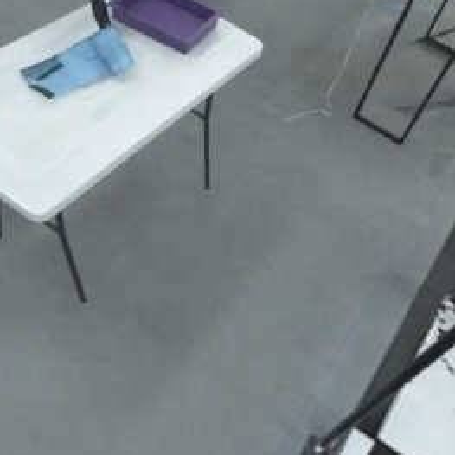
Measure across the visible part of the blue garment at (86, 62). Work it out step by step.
Actual size ≈ 34.5 cm
Endpoints: (35, 89), (125, 43)
Size in pixels = √((125 - 35)² + (89 - 43)²) = 101 px
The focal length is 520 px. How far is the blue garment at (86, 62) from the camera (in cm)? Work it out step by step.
Distance = focal length · actual size / size in pixels = 520 · 34.5 / 101 = 177.6 cm
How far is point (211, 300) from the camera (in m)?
2.281
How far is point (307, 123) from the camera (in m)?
3.034
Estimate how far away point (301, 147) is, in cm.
291.5
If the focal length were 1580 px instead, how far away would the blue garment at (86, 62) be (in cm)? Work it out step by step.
Distance = focal length · actual size / size in pixels = 1580 · 34.5 / 101 = 539.7 cm
